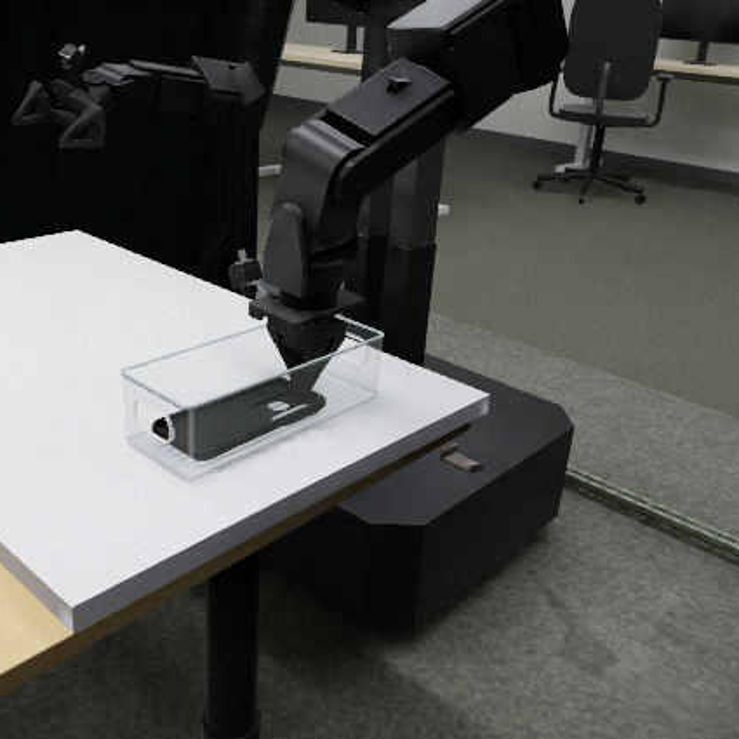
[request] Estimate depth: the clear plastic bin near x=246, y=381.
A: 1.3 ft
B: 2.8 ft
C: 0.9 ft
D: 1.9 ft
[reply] B
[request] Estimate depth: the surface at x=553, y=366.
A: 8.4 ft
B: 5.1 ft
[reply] A
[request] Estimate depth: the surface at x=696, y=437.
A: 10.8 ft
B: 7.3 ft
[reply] B
